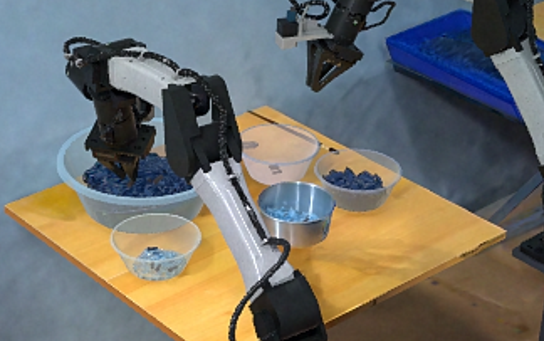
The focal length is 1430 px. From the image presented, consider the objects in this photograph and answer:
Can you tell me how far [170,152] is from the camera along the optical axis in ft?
6.54

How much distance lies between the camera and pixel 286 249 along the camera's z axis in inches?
74.38

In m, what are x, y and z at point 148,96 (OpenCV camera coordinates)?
(-0.178, -0.107, 2.055)

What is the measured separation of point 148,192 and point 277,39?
1.106 ft

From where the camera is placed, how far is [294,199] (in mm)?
2383

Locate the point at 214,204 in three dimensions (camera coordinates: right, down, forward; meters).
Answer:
(-0.080, 0.046, 1.968)

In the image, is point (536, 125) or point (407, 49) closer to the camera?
point (536, 125)

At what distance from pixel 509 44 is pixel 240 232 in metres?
0.58

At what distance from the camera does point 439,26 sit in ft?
9.81

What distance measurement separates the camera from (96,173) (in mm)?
2415

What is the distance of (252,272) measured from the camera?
192.5 centimetres

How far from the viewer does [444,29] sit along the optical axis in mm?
3016

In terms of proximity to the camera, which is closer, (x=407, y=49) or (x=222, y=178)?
(x=222, y=178)

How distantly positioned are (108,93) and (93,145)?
116 millimetres

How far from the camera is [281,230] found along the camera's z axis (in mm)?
2283

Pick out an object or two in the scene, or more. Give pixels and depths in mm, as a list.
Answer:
- blue crate (462,26): 3064 mm

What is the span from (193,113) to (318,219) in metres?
0.39

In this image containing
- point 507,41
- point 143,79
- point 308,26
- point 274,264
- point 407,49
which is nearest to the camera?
point 274,264
